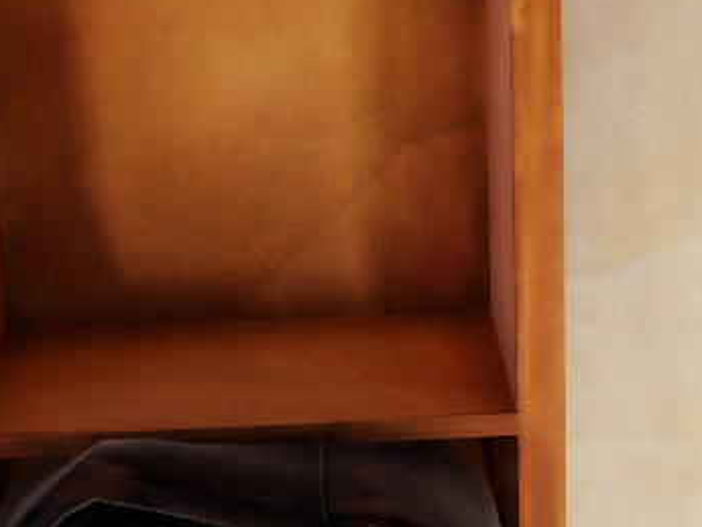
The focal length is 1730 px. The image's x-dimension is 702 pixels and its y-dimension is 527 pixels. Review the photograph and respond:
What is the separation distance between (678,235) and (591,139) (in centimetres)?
2.3

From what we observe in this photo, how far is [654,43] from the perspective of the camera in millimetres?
284

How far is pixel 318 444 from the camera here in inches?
9.87

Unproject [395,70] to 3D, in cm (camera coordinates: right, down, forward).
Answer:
(0.7, -3.1, 27.9)

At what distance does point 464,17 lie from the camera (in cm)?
27.7

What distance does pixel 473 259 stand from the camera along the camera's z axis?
0.948ft

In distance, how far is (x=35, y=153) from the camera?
0.283m

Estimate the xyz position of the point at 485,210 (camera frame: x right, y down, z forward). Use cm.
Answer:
(2.2, -0.9, 28.7)

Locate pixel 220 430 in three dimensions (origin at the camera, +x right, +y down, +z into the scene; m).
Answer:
(-0.018, 0.024, 0.250)

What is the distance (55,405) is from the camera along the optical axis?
0.260m

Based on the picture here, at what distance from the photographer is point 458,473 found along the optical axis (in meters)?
0.255

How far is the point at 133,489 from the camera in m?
0.222

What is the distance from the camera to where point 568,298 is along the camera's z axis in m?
0.297

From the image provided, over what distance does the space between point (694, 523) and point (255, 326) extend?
0.088 metres
